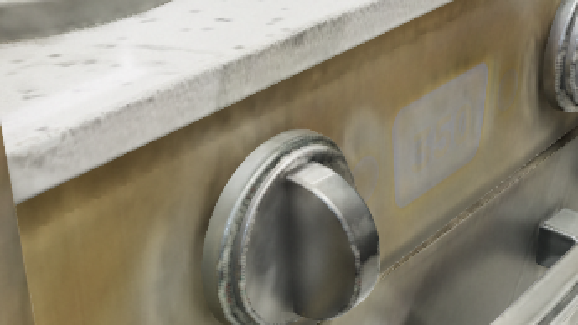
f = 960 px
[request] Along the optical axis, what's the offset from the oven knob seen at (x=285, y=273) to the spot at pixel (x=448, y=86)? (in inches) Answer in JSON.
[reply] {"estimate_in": 2.9}
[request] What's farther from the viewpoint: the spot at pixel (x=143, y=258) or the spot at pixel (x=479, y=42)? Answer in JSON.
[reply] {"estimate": "spot at pixel (x=479, y=42)"}
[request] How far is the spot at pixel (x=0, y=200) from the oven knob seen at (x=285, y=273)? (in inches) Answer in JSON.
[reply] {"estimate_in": 3.6}
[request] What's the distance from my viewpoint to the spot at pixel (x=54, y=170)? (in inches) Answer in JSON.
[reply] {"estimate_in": 7.5}
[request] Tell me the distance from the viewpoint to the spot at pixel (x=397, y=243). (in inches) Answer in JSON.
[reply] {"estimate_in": 12.7}
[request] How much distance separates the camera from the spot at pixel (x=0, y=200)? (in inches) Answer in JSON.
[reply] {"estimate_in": 7.0}
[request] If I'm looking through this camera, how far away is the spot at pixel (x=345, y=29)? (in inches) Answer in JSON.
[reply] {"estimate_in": 10.3}
